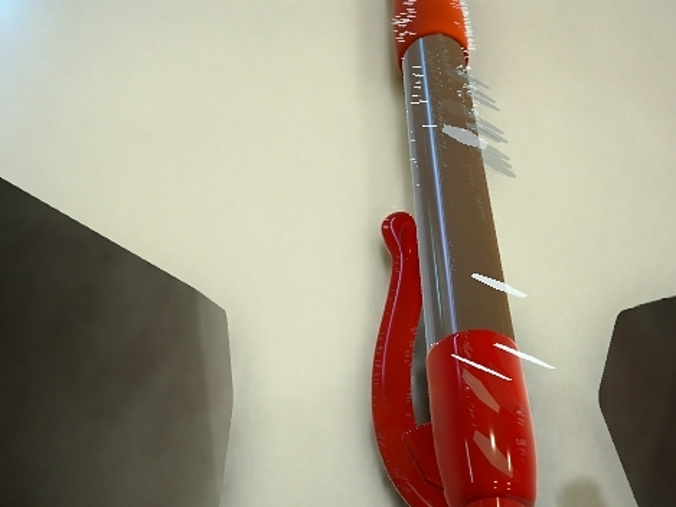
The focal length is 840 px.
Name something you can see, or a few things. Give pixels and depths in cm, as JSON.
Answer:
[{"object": "pen", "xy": [436, 258], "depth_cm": 10.1}]

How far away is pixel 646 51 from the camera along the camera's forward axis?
0.494 feet

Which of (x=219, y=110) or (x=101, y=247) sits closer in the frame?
(x=101, y=247)

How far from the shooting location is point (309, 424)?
0.096 m

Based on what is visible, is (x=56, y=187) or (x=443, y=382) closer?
(x=443, y=382)

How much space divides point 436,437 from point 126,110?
0.080 metres

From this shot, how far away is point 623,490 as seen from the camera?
0.091m

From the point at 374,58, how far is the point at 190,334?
9.9 centimetres

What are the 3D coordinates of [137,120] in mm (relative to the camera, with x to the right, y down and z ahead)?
(-32, -22, 136)

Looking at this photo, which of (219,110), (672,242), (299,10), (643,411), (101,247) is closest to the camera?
(101,247)

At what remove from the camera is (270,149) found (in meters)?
0.131

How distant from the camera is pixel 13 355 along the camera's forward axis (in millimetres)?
30

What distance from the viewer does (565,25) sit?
6.16 inches

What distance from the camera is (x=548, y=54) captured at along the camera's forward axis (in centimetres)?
15.0

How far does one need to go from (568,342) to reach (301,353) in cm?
3.3

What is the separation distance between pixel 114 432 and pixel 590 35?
0.135 metres

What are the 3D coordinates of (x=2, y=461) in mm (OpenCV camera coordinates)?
(-12, 7, 29)

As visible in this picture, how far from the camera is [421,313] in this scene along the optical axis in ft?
0.354
